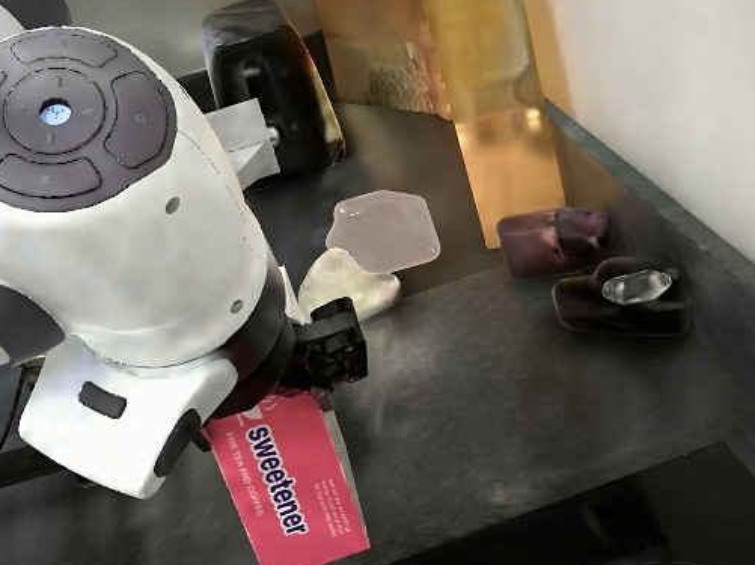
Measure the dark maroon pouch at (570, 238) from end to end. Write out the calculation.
Real size ~ 10.2 cm
Edges: (502, 249), (611, 233)
Size in the image = sqrt((611 - 502)**2 + (249 - 233)**2) = 110 px
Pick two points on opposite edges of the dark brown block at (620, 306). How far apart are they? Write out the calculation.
Real size ~ 6.3 cm
Edges: (620, 257), (620, 334)
Size in the image = 334 - 257 = 77 px
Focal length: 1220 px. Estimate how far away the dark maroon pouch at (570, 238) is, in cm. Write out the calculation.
Depth = focal length * real size / size in the image = 1220 * 10.2 / 110 = 113.1 cm
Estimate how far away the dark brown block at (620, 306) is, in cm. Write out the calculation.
Depth = focal length * real size / size in the image = 1220 * 6.3 / 77 = 99.8 cm
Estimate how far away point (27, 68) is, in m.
0.400
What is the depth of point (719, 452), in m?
0.827
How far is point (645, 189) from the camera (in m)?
1.005
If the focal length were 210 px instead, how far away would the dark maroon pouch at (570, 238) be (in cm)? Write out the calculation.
Depth = focal length * real size / size in the image = 210 * 10.2 / 110 = 19.5 cm
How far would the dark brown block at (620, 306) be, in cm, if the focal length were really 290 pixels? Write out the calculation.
Depth = focal length * real size / size in the image = 290 * 6.3 / 77 = 23.7 cm
